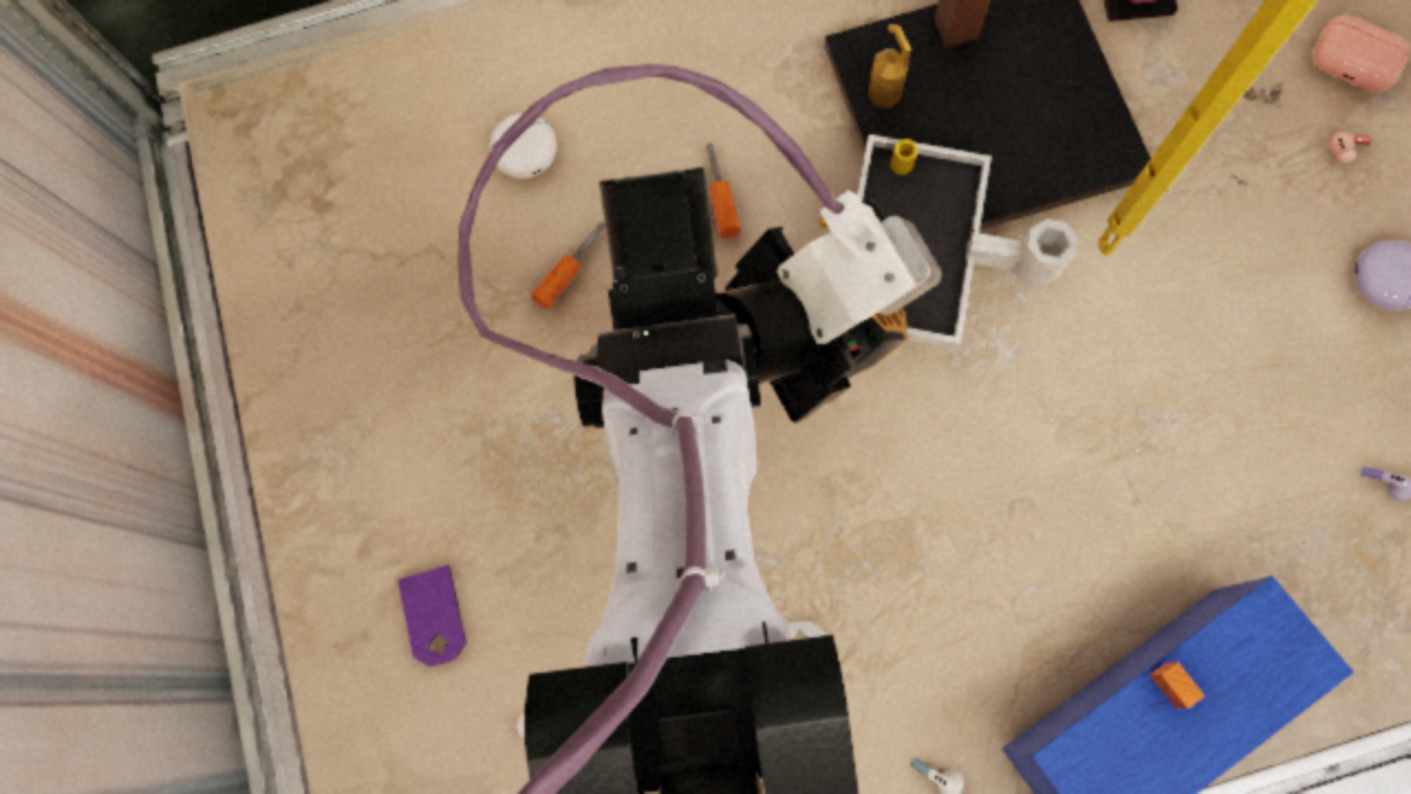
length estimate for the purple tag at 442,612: 0.063 m
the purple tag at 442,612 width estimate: 0.038 m
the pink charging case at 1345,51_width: 0.061 m
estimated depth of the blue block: 0.597 m
